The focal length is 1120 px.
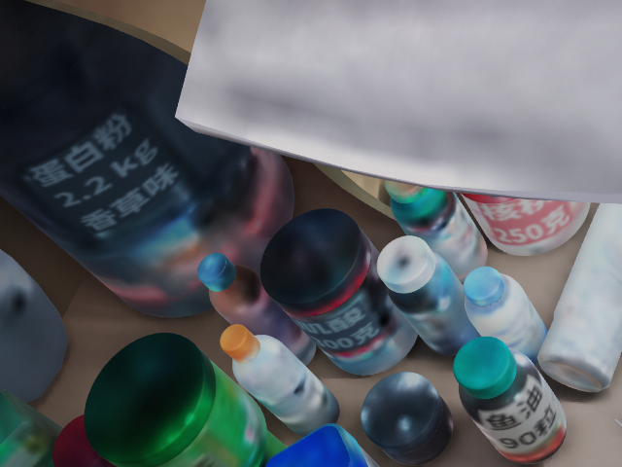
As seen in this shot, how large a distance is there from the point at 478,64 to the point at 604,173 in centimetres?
5.9

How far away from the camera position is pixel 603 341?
2.513 feet

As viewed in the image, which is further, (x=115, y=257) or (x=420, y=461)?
(x=115, y=257)

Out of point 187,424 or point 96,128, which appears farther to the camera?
point 96,128

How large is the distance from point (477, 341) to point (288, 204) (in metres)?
0.320

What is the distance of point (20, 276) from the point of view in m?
0.978

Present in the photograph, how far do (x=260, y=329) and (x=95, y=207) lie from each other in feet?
0.526

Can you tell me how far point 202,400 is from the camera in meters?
0.726

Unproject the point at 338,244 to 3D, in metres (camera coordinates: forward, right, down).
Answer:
(0.818, 0.020, 0.008)

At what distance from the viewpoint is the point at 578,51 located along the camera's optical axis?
349mm

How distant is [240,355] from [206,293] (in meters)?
0.191

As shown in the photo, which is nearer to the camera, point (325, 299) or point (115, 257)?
point (325, 299)

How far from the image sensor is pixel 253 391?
821 mm

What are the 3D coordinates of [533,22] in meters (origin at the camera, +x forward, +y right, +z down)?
(0.360, 0.071, -0.067)

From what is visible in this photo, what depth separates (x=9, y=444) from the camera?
82.2 centimetres

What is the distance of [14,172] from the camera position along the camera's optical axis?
85.2 cm

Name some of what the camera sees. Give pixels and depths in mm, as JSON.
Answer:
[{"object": "low black jar", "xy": [406, 423], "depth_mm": 801}, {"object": "pill bottle", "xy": [493, 396], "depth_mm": 720}, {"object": "small white bottle", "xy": [267, 360], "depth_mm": 809}]

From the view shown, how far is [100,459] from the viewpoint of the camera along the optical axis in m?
0.779
